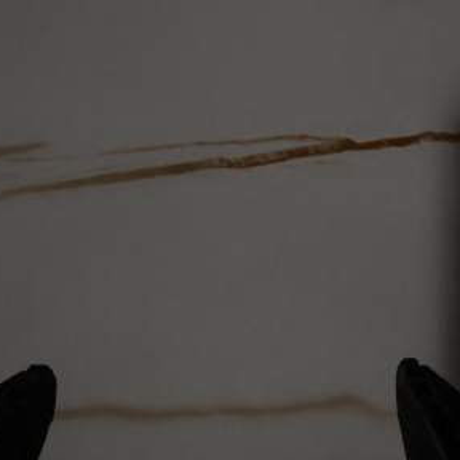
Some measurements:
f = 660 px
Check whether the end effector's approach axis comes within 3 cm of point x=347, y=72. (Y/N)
N
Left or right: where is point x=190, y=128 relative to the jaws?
Horizontally, point x=190, y=128 is offset from the gripper to the left.
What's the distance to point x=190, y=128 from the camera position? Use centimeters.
The picture puts point x=190, y=128 at a depth of 23.6 cm.
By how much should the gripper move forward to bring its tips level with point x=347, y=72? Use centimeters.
The remaining forward travel before the fingers are even with point x=347, y=72 is 17.9 cm.
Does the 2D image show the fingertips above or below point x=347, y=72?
The fingertips appear below point x=347, y=72 in the 2D image.
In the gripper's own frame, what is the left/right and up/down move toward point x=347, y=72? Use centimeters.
The alignment correction needed for point x=347, y=72 in the gripper frame is 3.3 cm right and 2.6 cm up.
